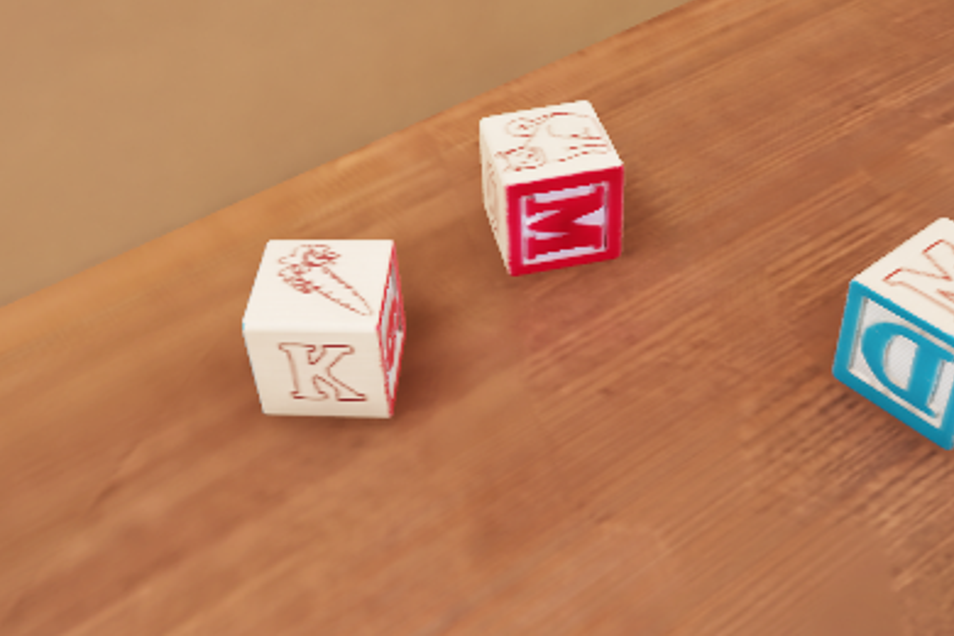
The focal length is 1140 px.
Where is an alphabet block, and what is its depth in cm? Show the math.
Location: (539, 214)
Edges: (541, 108), (567, 266)
Size in pixels = √((567 - 541)² + (266 - 108)²) = 160 px
Real size ≈ 4.1 cm
Distance = focal length × real size / size in pixels = 1140 × 4.1 / 160 = 29.2 cm
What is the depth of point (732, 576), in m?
0.22
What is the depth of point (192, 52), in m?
0.30
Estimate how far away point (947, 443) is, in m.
0.23
